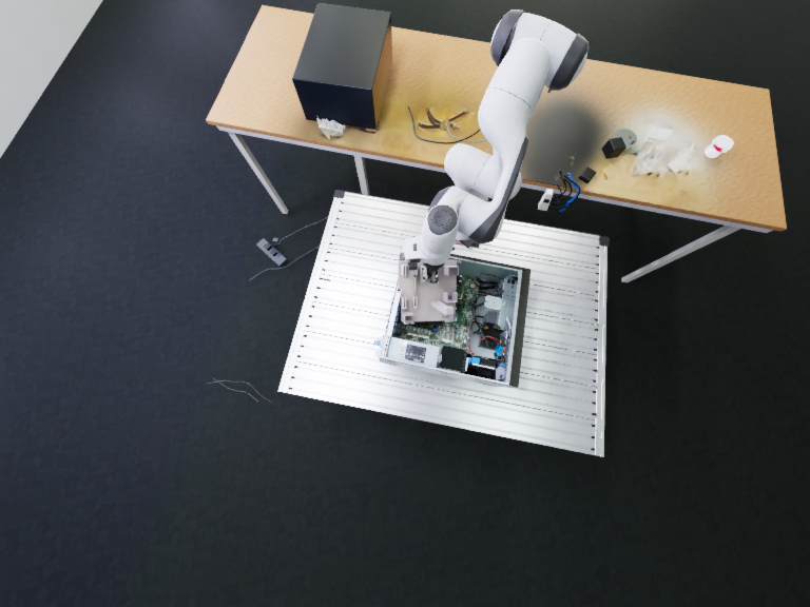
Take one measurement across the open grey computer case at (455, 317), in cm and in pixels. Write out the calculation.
Real span ~ 42.2 cm
Opposite edges: (444, 376), (467, 257)
Apparent span = sqrt((467 - 444)**2 + (376 - 257)**2) = 121 px
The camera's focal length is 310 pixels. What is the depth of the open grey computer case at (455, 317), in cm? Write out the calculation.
Depth = focal length * real span / apparent span = 310 * 42.2 / 121 = 108.1 cm
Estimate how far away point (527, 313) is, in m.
1.234
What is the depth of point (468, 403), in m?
1.140
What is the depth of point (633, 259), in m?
2.147
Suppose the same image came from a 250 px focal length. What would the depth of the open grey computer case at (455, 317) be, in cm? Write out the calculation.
Depth = focal length * real span / apparent span = 250 * 42.2 / 121 = 87.2 cm
